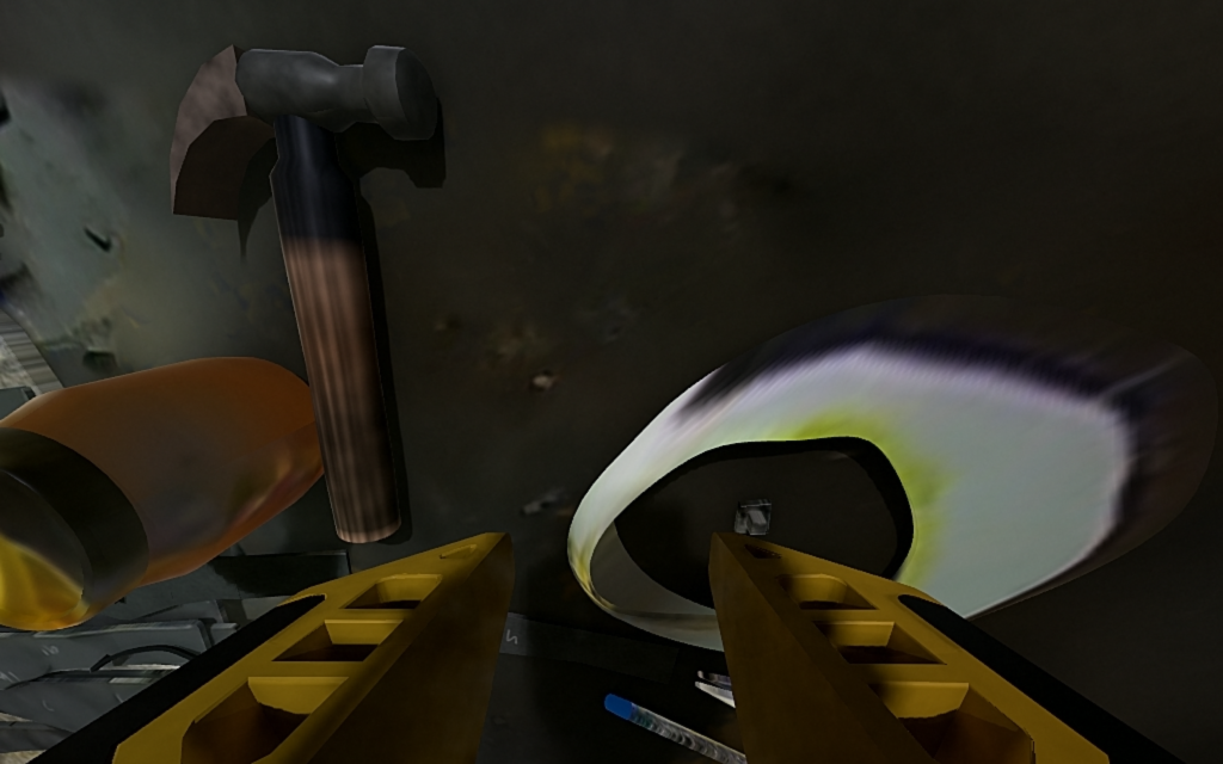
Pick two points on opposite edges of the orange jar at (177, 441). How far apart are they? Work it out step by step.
Real size ≈ 6.9 cm
Opposite edges: (131, 373), (243, 537)
Size in the image = √((243 - 131)² + (537 - 373)²) = 199 px
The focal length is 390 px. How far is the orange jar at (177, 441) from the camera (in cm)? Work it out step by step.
Depth = focal length · real size / size in the image = 390 · 6.9 / 199 = 13.5 cm
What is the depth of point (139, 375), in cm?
14.1
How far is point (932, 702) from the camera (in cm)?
4.3
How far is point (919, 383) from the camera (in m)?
0.158
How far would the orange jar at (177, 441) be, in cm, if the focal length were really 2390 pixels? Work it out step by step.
Depth = focal length · real size / size in the image = 2390 · 6.9 / 199 = 82.9 cm
